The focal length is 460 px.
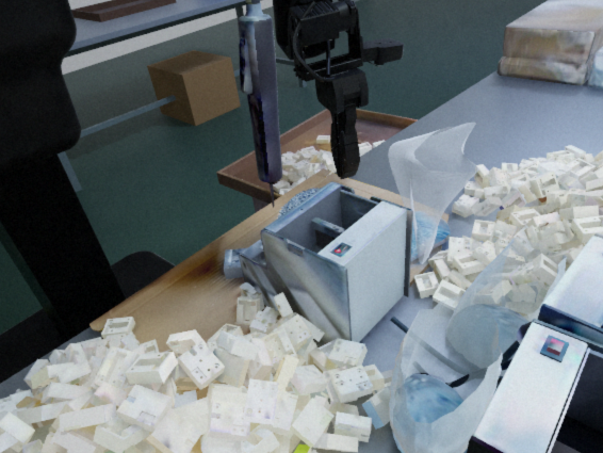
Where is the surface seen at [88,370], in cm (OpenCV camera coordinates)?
(-20.5, 13.9, 43.9)

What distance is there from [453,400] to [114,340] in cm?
39.3

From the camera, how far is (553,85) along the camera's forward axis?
45.21 inches

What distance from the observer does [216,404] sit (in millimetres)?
398

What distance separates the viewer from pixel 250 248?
60.3 cm

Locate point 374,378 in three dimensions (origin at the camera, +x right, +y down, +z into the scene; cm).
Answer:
(7.8, 16.2, 48.3)

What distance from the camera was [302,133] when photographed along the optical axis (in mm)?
1355

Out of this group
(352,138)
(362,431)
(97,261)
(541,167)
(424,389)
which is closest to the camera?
(362,431)

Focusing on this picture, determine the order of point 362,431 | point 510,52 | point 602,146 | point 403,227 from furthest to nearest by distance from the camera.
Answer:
1. point 510,52
2. point 602,146
3. point 403,227
4. point 362,431

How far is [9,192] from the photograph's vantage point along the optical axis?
0.872 metres

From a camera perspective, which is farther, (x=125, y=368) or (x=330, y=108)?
(x=330, y=108)

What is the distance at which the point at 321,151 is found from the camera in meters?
1.139

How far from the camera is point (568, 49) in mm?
1107

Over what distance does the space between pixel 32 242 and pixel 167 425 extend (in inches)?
28.35

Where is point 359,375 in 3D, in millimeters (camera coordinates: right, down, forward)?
(60, 154, 470)

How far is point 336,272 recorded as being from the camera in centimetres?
46.8

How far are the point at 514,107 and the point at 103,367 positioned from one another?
3.377 ft

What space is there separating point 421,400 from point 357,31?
20.30 inches

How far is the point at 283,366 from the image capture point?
439mm

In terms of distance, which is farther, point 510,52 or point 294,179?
point 510,52

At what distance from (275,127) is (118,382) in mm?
325

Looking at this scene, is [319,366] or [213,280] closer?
[319,366]

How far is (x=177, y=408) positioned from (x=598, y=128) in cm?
97.1
